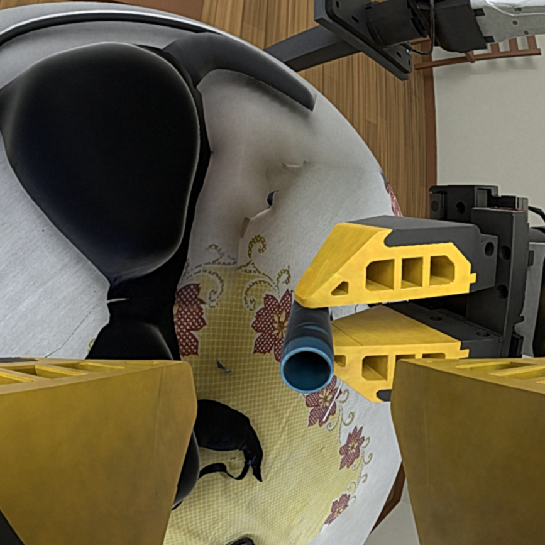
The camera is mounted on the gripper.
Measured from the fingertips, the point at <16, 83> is 19.2 cm away.
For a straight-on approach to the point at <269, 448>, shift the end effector 3.4 cm to the left and 20.4 cm down.
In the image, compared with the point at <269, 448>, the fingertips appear higher.
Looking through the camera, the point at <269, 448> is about 32.6 cm away.
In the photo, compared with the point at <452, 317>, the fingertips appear lower.
